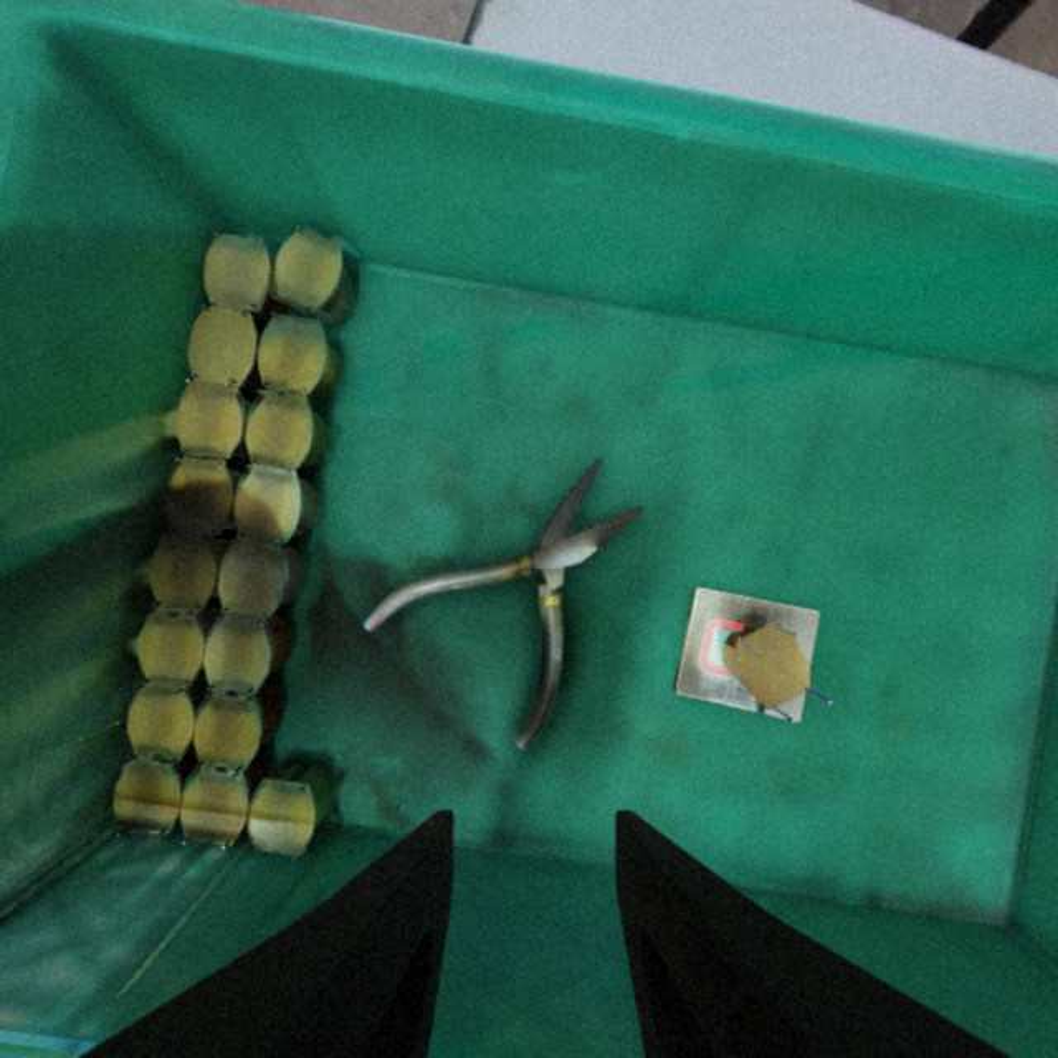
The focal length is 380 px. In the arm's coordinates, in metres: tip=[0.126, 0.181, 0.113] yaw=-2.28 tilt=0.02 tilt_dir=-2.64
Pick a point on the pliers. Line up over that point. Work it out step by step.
Pliers: pixel (551, 549)
Where the gripper would land: (527, 656)
Gap right in the picture ~ 0.009 m
Gap up in the picture ~ 0.049 m
Picture right, in the arm's axes = (cos(yaw), sin(yaw)) = (cos(-2.28), sin(-2.28)) = (-0.651, -0.759)
Picture up, in the arm's axes = (-sin(yaw), cos(yaw)) = (0.759, -0.651)
Move = gap right * picture right + gap up * picture up = 0.009 * (-0.651, -0.759) + 0.049 * (0.759, -0.651) = (0.031, -0.039) m
Goal = tip + move = (0.126, 0.181) + (0.031, -0.039) = (0.157, 0.142) m
Distance to move = sqrt(0.031**2 + (-0.039)**2) = 0.050 m
Lined up before the move (within 0.02 m)? 0.050 >= 0.02, so no
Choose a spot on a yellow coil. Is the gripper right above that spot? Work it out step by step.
Yellow coil: pixel (217, 787)
Where the gripper would land: (527, 656)
Gap right in the picture ~ -0.126 m
Gap up in the picture ~ -0.047 m
Picture right, in the arm's axes = (cos(yaw), sin(yaw)) = (cos(-2.28), sin(-2.28)) = (-0.651, -0.759)
Picture up, in the arm's axes = (-sin(yaw), cos(yaw)) = (0.759, -0.651)
Move = gap right * picture right + gap up * picture up = -0.126 * (-0.651, -0.759) + (-0.047) * (0.759, -0.651) = (0.046, 0.126) m
Goal = tip + move = (0.126, 0.181) + (0.046, 0.126) = (0.172, 0.307) m
Distance to move = sqrt(0.046**2 + 0.126**2) = 0.134 m
Lined up (within 0.02 m)? 0.134 >= 0.02, so no
